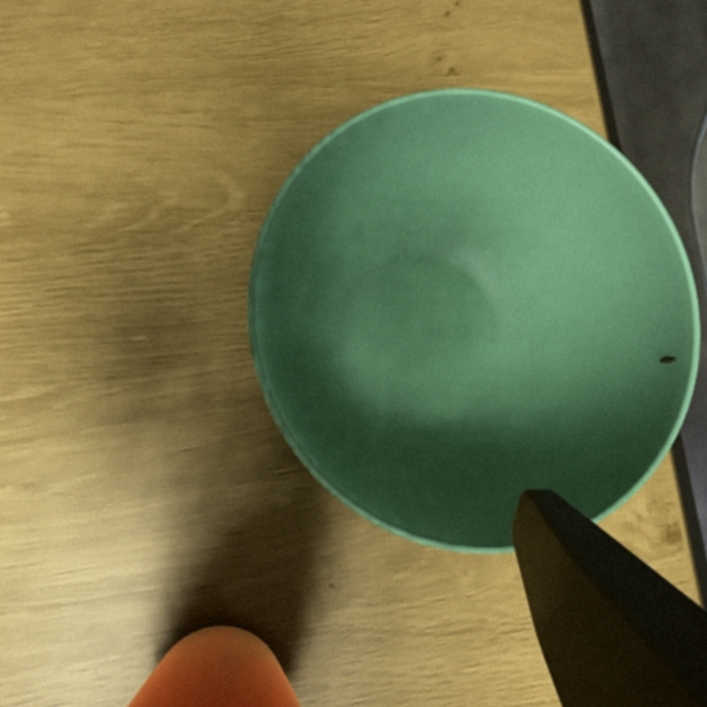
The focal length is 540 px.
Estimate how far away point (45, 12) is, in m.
0.233
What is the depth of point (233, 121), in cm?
23.7
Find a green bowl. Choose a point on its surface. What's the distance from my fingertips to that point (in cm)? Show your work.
Where the fingertips would meet: pixel (243, 512), depth: about 8.4 cm
Green bowl: pixel (399, 381), depth: about 22.8 cm
Ahead = object depth - fingertip depth = 22.8 - 8.4 = 14.4 cm
Right of the fingertips: about 5.0 cm
Down from the fingertips: about -1.4 cm
Total distance = sqrt(ahead^2 + right^2 + down^2) = sqrt(14.4^2 + 5.0^2 + (-1.4)^2) = 15.3 cm
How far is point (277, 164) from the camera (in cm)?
23.7
